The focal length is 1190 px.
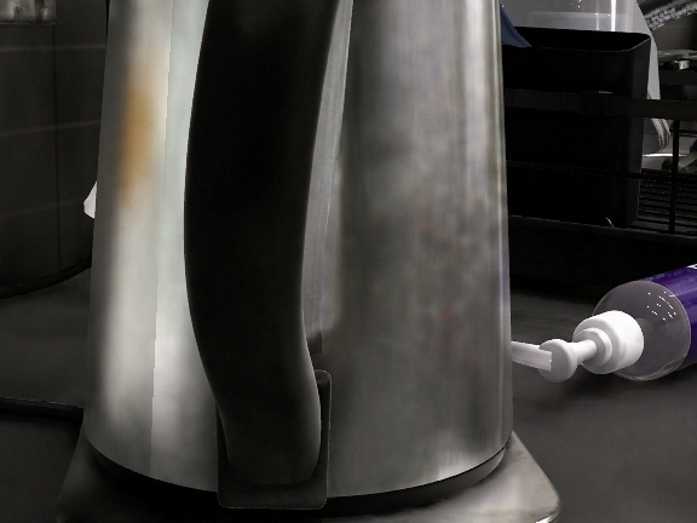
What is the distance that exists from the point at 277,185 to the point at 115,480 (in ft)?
0.531

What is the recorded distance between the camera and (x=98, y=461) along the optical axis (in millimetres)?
411

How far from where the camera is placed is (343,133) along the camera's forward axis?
350 millimetres

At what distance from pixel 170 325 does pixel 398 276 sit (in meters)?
0.072

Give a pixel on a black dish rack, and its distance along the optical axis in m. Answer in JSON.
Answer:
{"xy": [660, 105], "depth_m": 0.651}

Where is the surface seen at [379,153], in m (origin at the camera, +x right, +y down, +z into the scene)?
(0.009, -0.032, 0.354)

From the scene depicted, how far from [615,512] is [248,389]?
6.65 inches

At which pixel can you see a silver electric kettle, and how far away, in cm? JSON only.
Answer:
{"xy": [289, 367], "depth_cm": 30.8}

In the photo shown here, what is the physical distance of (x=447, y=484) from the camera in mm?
383

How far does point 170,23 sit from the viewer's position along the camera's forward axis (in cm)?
35.6

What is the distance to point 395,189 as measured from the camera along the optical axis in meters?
0.357

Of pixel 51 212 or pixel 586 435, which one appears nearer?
pixel 586 435

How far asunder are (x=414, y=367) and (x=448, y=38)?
10.2 cm

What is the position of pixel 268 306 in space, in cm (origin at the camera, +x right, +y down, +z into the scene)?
(-2.0, 1.1, 29.1)

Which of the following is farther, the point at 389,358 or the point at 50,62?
the point at 50,62

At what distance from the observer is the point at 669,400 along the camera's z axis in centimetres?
54.1

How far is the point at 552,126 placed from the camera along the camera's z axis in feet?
2.287

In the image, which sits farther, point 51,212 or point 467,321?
point 51,212

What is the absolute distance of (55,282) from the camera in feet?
2.326
